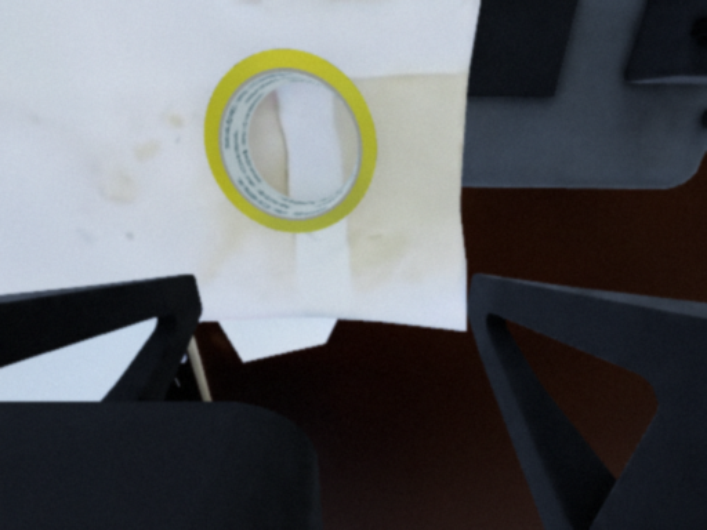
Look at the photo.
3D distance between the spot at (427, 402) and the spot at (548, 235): 625 mm
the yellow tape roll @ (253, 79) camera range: 158 mm
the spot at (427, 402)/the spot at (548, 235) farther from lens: the spot at (427, 402)
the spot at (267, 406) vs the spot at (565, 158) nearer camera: the spot at (565, 158)
